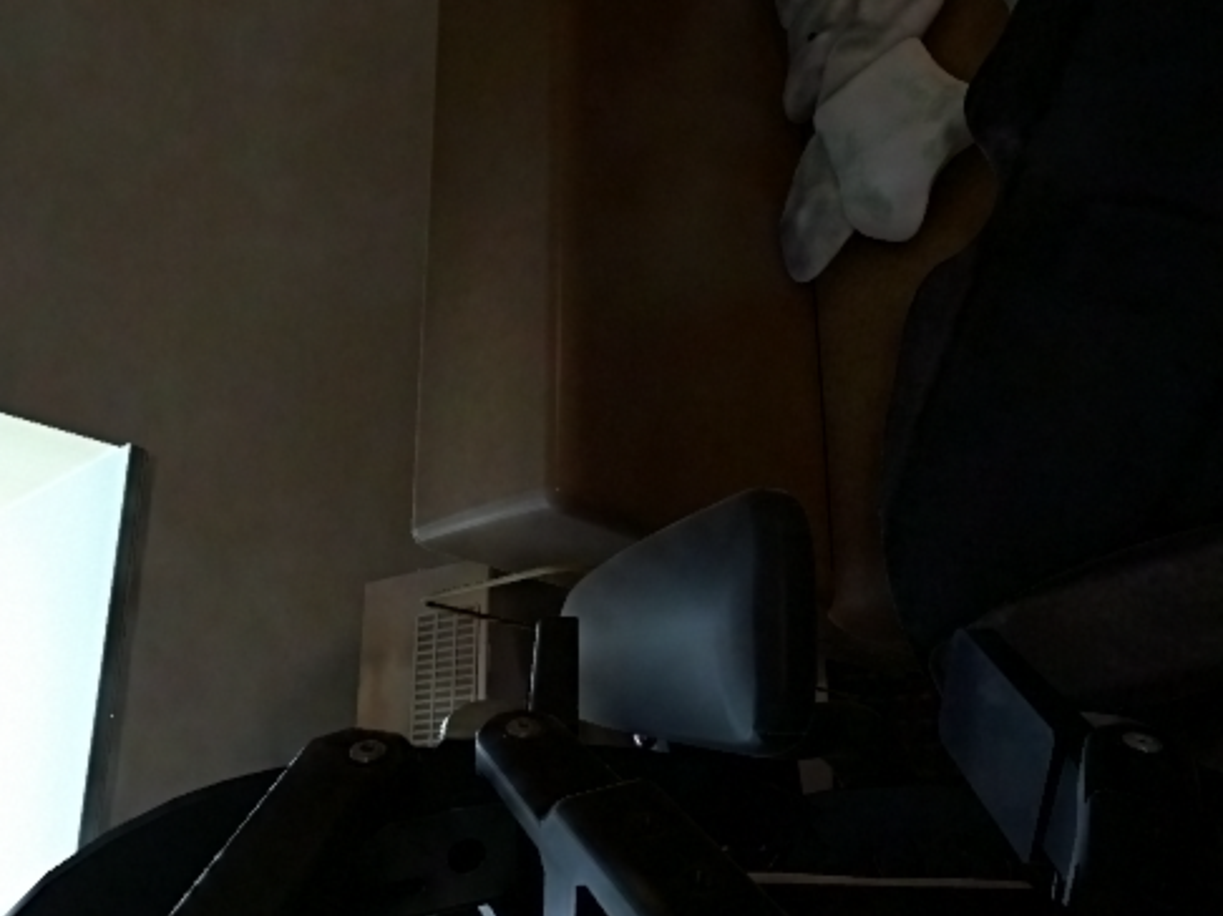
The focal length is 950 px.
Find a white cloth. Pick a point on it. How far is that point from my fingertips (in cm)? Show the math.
Where the fingertips would meet: at (756, 657), depth ≈ 17.0 cm
White cloth: at (816, 220), depth ≈ 60.9 cm
Ahead = object depth - fingertip depth = 60.9 - 17.0 = 43.9 cm
Right of the fingertips ≈ 11.6 cm
Down from the fingertips ≈ -23.6 cm
Total distance = sqrt(ahead^2 + right^2 + down^2) = sqrt(43.9^2 + 11.6^2 + (-23.6)^2) = 51.2 cm
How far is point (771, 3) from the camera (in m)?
0.700
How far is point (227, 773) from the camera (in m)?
0.542
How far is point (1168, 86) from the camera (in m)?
0.425
